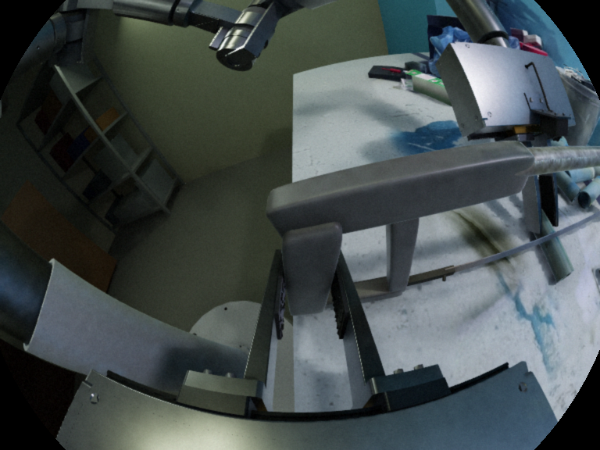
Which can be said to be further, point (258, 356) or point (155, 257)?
point (155, 257)

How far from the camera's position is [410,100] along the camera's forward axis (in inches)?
14.31

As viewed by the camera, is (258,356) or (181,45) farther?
(181,45)

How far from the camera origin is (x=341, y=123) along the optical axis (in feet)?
1.202

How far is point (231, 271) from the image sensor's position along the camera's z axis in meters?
1.187

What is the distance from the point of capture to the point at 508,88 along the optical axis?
109 millimetres

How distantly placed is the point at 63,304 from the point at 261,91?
1.630 metres

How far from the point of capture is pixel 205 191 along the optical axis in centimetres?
179.4

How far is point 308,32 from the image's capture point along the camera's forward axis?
3.488 ft

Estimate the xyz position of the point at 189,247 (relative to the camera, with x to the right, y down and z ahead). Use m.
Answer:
(-0.768, 0.155, 1.422)

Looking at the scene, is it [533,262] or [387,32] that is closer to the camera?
[533,262]

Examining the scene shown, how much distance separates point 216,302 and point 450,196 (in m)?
1.213

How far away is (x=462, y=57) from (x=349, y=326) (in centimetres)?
22.2

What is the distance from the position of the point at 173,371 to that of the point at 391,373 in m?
0.398

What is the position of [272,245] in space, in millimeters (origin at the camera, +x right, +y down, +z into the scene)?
(-151, 113, 1211)

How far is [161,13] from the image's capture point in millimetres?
189

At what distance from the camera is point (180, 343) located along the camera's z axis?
36.9 centimetres
